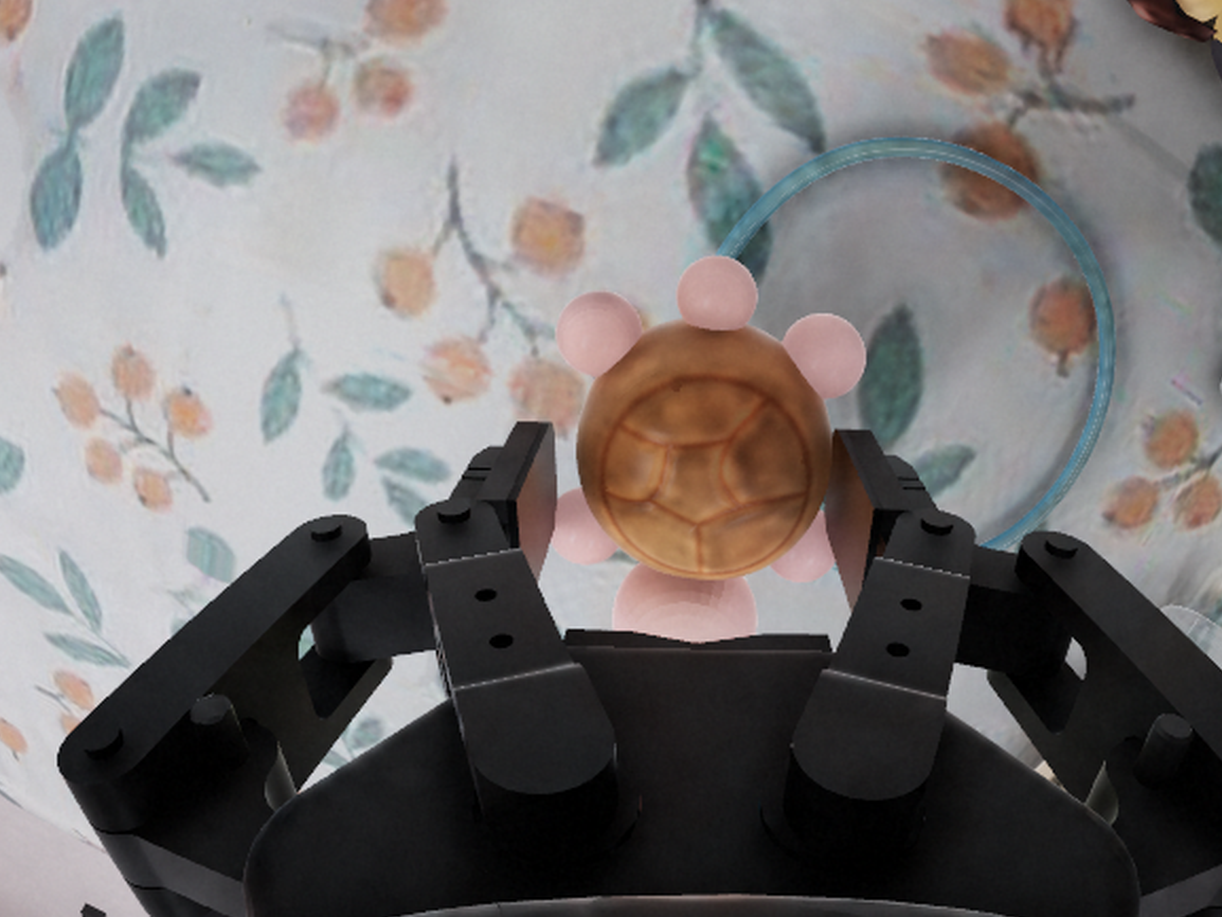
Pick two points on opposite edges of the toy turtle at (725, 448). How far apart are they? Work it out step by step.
Actual span ≈ 4.7 cm
Edges: (576, 446), (832, 451)
Span in pixels = √((832 − 576)² + (451 − 446)²) = 256 px
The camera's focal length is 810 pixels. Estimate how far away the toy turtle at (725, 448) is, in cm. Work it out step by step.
Depth = focal length × actual span ÷ span in pixels = 810 × 4.7 ÷ 256 = 14.9 cm
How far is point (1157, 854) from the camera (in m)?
0.07
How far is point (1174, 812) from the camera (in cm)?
7.2
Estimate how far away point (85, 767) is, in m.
0.07
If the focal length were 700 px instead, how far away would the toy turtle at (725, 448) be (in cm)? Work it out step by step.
Depth = focal length × actual span ÷ span in pixels = 700 × 4.7 ÷ 256 = 12.9 cm
